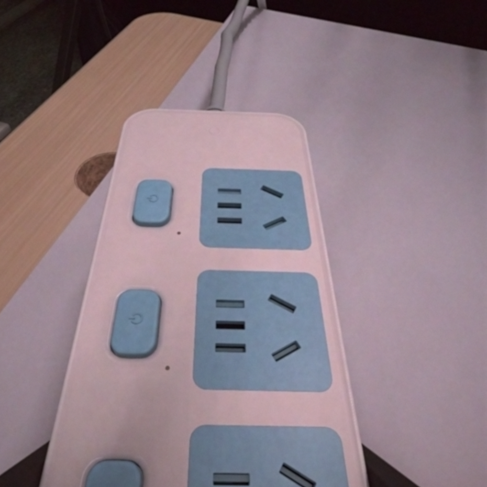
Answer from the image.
Prompt: how far forward must the claw go to be level with the grey power cord
[cm] Number only.
Response: 13.8

Prompt: From the jaws, how far left or right is the grey power cord, in cm? Number only. Positive means right.
Response: 0.7

Prompt: Determine, in the wrist camera frame, whether the TCP must shift up or down to point straight at the grey power cord.
Response: up

